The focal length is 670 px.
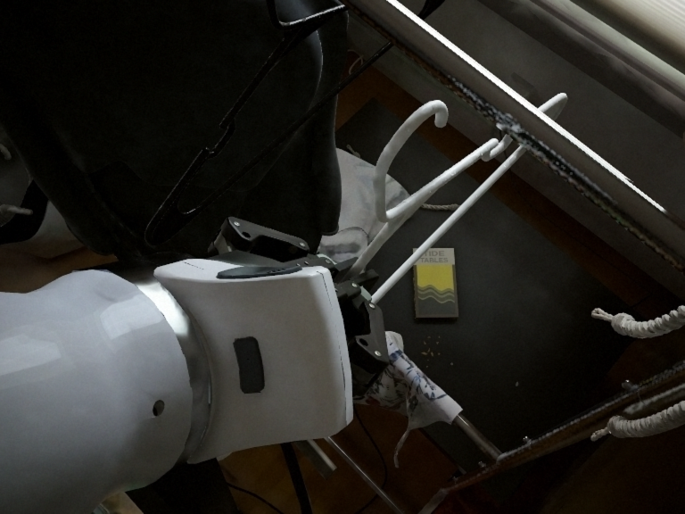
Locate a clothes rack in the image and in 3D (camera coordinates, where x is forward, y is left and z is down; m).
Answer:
(545,138), at (0.408, -0.123, -0.071)

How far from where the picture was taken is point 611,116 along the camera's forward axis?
1764 mm

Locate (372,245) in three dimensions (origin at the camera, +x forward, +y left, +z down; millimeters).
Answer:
(439, -19, -7)

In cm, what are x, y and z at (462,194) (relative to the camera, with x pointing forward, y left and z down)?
(173.0, -30.7, -16.1)

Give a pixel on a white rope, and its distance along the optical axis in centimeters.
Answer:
(668, 417), 45.4 centimeters

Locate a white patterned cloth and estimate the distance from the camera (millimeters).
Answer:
(409, 391), 1208 millimeters

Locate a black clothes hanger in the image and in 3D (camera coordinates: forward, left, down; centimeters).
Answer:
[158,226], at (60.8, 16.6, -2.8)

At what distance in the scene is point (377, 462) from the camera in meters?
1.92

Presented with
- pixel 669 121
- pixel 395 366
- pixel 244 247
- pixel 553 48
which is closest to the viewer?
pixel 244 247

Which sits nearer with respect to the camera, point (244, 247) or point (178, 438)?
point (178, 438)

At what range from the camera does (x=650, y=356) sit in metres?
2.02

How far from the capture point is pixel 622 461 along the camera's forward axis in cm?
146.6

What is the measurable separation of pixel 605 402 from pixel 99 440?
0.52m

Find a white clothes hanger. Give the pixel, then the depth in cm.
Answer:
(410, 207), 43.3 cm

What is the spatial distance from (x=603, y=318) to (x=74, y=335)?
514mm

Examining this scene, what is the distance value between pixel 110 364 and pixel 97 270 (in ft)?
0.17

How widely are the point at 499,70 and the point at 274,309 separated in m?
1.87

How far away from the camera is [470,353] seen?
1.57m

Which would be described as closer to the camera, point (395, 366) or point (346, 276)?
point (346, 276)

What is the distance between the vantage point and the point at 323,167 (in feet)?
3.41

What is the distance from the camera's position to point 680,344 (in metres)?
2.03

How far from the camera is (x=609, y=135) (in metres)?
1.82
